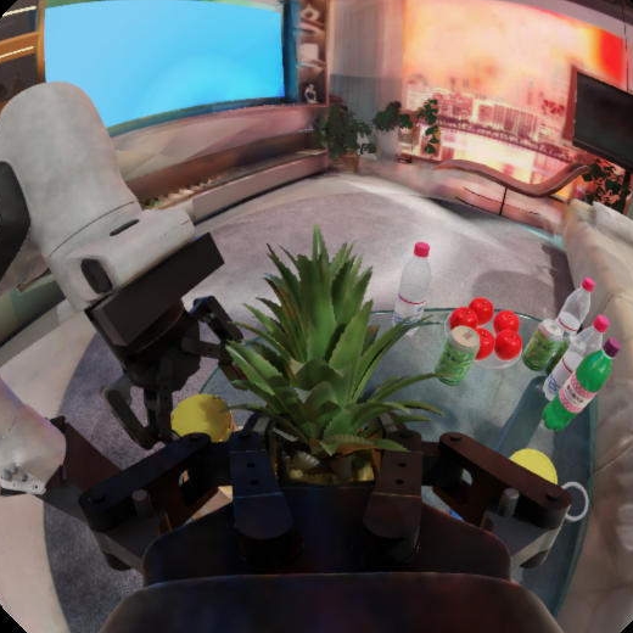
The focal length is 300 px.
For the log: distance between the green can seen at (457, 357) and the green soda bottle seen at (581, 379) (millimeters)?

241 mm

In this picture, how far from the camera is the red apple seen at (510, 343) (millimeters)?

549 mm

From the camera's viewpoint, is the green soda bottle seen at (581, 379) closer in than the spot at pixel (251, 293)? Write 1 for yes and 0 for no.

1

